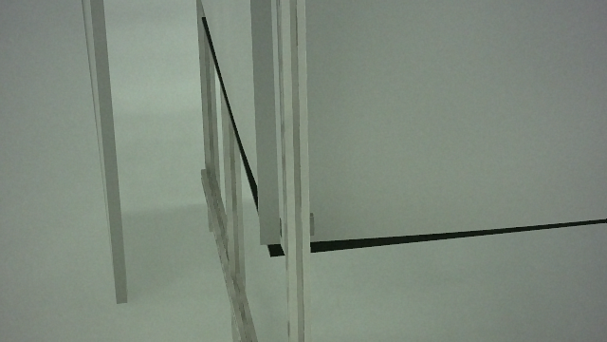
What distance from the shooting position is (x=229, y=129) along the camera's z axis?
2.95 m

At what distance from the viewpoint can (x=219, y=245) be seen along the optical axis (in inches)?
125.98

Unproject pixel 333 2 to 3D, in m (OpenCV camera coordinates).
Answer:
(0.038, -0.213, 2.017)

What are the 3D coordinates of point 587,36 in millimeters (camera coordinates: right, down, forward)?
(372, -176, 2082)

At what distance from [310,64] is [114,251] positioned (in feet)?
4.28

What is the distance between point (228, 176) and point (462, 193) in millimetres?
911

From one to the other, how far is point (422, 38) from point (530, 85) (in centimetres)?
16.5

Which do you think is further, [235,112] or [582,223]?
[235,112]

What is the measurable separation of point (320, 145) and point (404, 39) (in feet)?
0.59

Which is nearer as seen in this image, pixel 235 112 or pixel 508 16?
pixel 508 16

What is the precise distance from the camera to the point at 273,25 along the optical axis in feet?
6.58

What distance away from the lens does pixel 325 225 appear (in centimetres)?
215.3

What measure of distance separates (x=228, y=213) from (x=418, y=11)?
107.2 cm

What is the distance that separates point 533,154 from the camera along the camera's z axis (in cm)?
214.4

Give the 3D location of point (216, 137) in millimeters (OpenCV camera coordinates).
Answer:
(-189, -73, 3465)

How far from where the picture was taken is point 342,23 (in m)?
2.03

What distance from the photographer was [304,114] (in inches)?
78.55

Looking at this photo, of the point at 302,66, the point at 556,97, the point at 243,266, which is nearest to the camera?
the point at 302,66

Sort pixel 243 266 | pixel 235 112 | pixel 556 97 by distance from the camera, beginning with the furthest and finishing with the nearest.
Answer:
1. pixel 243 266
2. pixel 235 112
3. pixel 556 97

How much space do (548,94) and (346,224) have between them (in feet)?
1.05

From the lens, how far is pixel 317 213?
2.14 metres

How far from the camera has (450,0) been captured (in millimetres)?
2035
